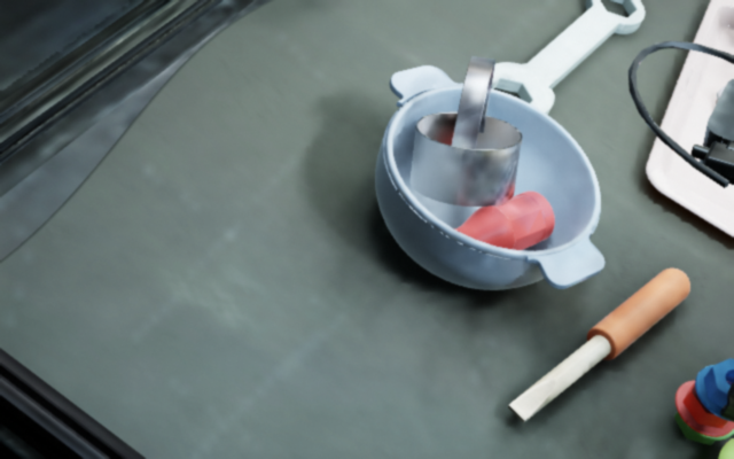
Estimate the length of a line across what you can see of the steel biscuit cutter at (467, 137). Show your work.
Real span ≈ 7.8 cm
Opposite edges: (458, 205), (479, 57)
Apparent span = sqrt((479 - 458)^2 + (205 - 57)^2) = 149 px
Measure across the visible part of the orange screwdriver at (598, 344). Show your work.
Real span ≈ 1.9 cm
Opposite edges: (588, 331), (611, 359)
Apparent span = sqrt((611 - 588)^2 + (359 - 331)^2) = 36 px
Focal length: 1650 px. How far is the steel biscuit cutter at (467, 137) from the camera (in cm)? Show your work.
Distance from the camera = focal length * real span / apparent span = 1650 * 7.8 / 149 = 86.4 cm
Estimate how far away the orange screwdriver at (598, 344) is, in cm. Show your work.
Distance from the camera = focal length * real span / apparent span = 1650 * 1.9 / 36 = 87.1 cm
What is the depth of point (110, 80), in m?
0.901
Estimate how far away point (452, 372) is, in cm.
84.5
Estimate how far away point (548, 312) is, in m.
0.892
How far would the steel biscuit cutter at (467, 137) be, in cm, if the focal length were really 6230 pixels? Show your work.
Distance from the camera = focal length * real span / apparent span = 6230 * 7.8 / 149 = 326.1 cm
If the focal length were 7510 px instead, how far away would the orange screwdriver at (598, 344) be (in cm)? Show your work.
Distance from the camera = focal length * real span / apparent span = 7510 * 1.9 / 36 = 396.4 cm
